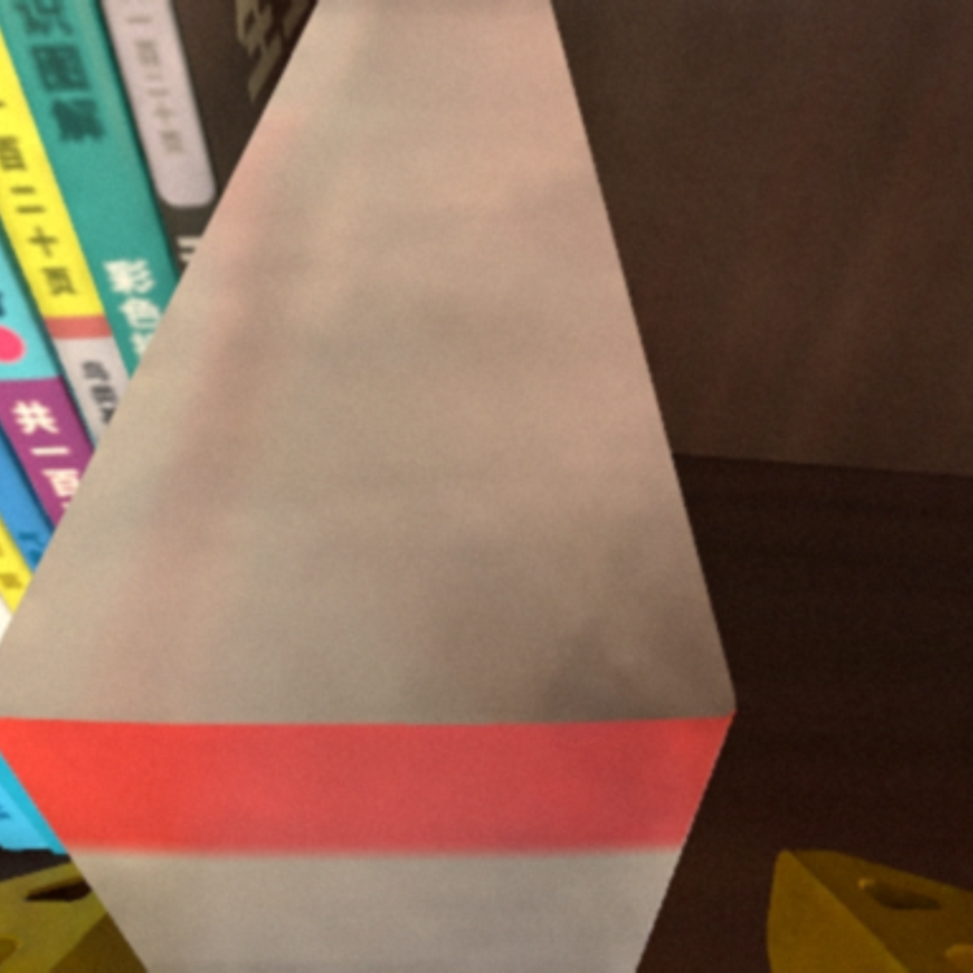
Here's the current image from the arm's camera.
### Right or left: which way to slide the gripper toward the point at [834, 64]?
That's right.

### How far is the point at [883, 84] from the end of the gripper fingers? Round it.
I'd put it at 27 cm.

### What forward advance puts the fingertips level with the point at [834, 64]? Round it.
21 cm forward.

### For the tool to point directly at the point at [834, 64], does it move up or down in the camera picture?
Up, toward the point at [834, 64].

